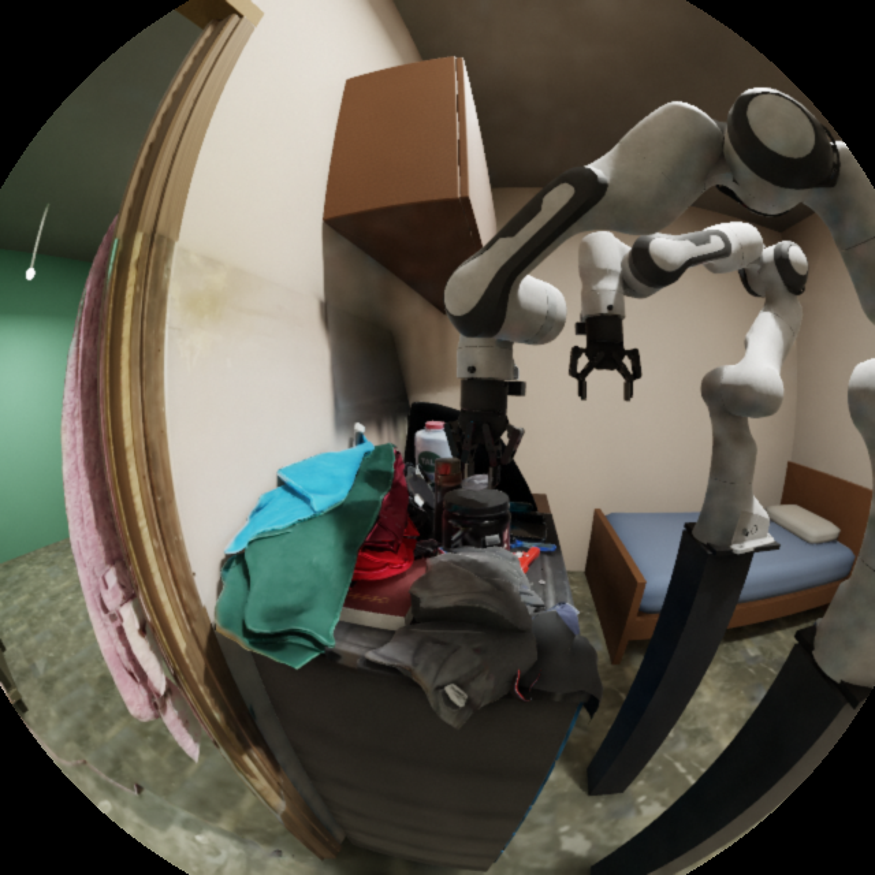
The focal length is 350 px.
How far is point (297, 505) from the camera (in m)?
0.482
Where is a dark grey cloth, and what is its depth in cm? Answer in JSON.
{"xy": [465, 658], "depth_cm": 32.4}
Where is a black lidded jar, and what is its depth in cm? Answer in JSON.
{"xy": [454, 537], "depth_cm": 56.8}
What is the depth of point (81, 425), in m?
0.249
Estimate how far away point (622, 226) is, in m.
0.285
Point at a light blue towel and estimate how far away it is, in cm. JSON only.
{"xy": [278, 510], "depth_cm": 46.4}
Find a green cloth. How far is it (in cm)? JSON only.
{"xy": [301, 591], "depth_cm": 38.0}
